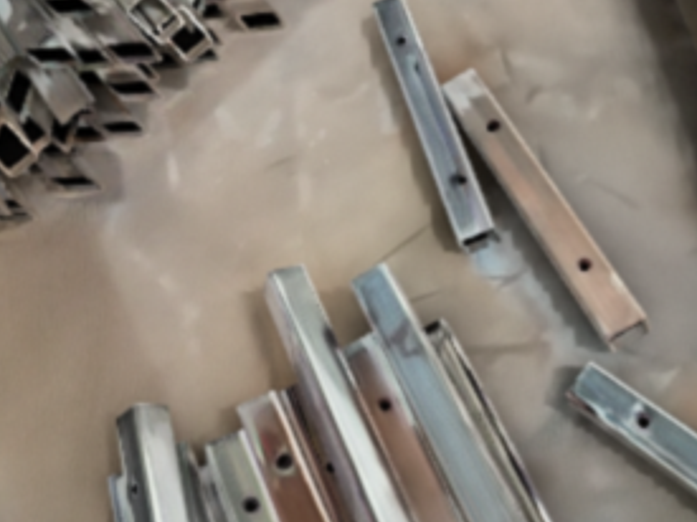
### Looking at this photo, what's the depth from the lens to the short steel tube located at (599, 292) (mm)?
About 330 mm

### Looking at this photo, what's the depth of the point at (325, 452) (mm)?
About 331 mm

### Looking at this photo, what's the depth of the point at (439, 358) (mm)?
About 343 mm

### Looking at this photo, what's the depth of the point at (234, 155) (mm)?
About 433 mm

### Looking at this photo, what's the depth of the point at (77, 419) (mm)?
About 409 mm

